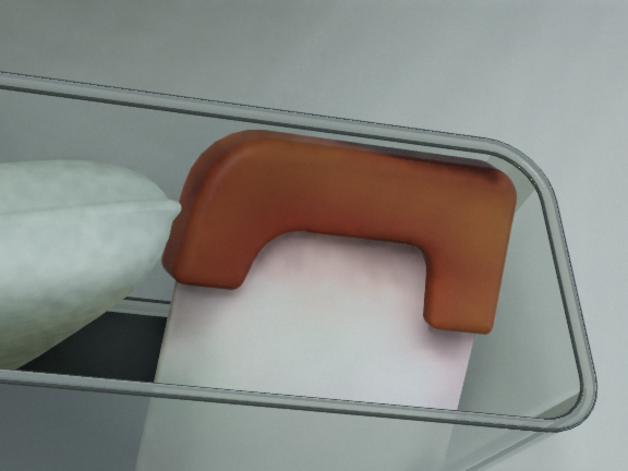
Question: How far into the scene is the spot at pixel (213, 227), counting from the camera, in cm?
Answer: 57.8 centimetres

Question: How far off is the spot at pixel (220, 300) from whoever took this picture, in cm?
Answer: 58.9 centimetres

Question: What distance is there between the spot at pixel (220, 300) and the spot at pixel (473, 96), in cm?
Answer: 14.1 centimetres

